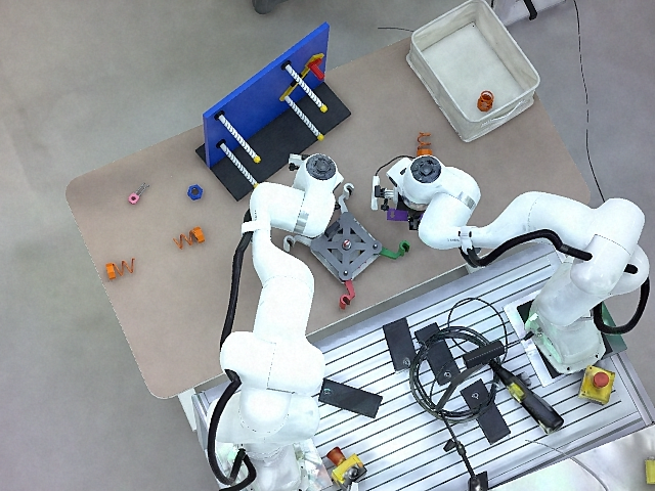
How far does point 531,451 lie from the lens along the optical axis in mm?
4496

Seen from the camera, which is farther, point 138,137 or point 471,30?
point 138,137

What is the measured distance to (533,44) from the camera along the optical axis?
5.619m

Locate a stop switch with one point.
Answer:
(596,381)

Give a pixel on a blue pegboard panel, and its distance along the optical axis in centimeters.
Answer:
(251, 152), 417.8 centimeters

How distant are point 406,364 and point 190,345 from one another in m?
0.551

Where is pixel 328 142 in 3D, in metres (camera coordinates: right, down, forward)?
(0.001, -0.259, 4.559)

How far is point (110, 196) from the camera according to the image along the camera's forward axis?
14.753ft

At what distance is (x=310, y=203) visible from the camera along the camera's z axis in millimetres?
4015

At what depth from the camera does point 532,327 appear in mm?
4554

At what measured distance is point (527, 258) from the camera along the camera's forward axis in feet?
15.234

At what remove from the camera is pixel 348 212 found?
4463 millimetres

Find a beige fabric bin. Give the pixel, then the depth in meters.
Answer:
(457, 64), 4.624 meters

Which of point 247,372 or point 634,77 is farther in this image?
point 634,77

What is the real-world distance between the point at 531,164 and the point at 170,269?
94.7 cm

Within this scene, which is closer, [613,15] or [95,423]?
[95,423]

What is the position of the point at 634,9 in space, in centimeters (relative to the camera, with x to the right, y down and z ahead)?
(96.0, -73.9, 566.5)

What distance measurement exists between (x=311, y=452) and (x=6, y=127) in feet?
5.340

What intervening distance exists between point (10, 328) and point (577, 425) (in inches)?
68.97

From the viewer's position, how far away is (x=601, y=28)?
5643 mm
